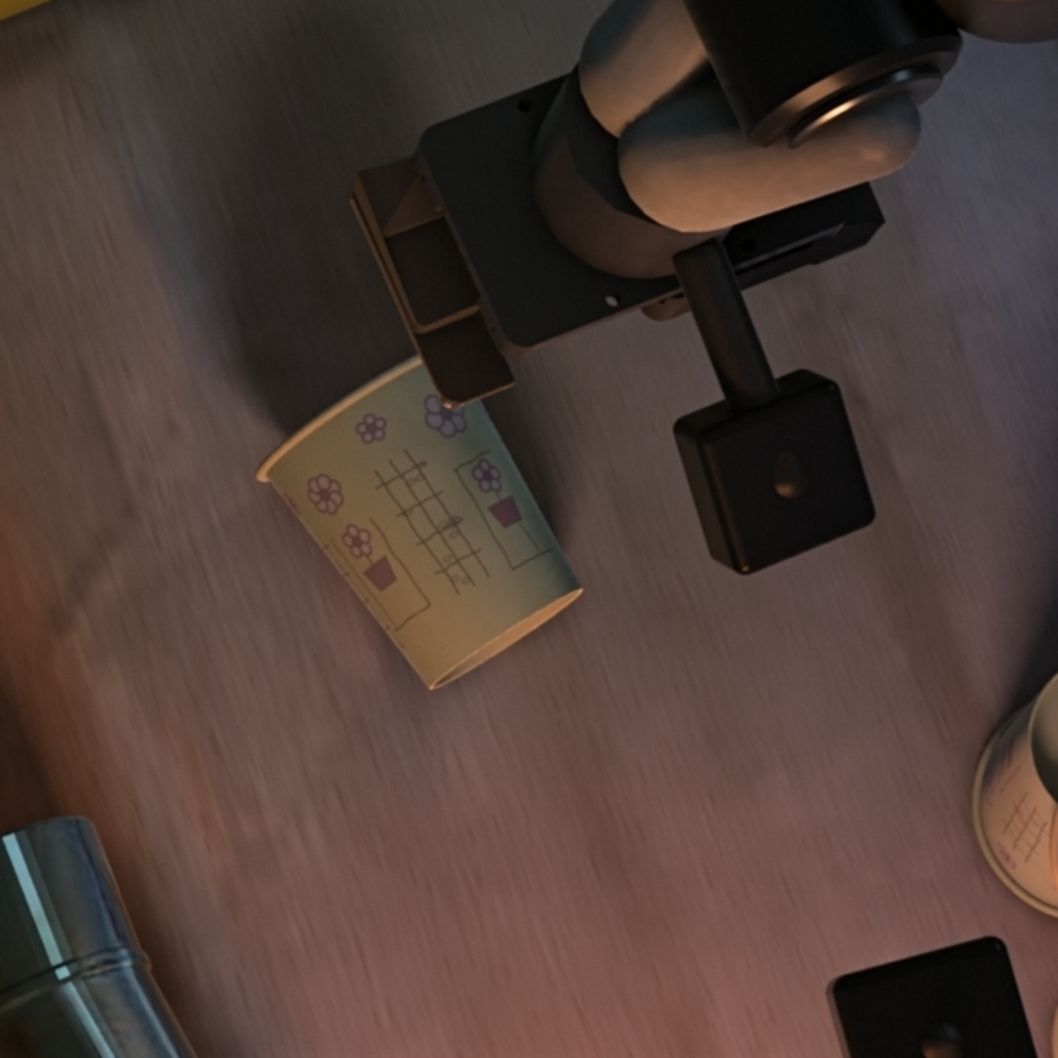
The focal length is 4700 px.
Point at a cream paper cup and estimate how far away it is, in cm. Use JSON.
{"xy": [477, 568], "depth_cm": 137.9}
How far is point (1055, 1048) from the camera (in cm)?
139.4
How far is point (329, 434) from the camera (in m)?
1.38
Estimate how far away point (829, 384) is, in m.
1.21
